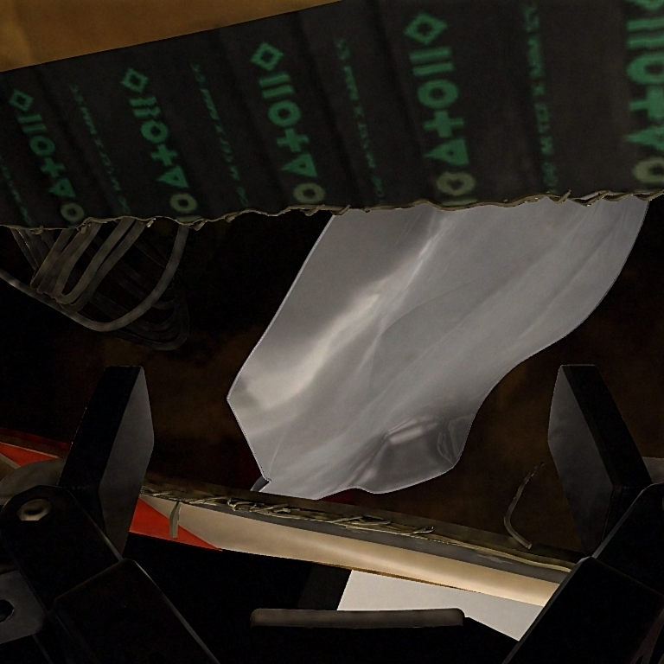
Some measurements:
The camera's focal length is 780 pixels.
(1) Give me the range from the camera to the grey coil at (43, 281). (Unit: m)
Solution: 0.286 m or so.
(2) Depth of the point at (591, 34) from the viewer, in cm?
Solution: It's roughly 11.1 cm from the lens.
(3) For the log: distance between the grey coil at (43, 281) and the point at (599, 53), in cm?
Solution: Roughly 22.7 cm in a straight line.
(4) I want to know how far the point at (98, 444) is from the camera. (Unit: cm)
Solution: Roughly 13.8 cm.
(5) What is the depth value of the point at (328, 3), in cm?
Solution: 12.6 cm, roughly.
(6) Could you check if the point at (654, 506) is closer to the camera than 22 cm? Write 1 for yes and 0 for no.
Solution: 1
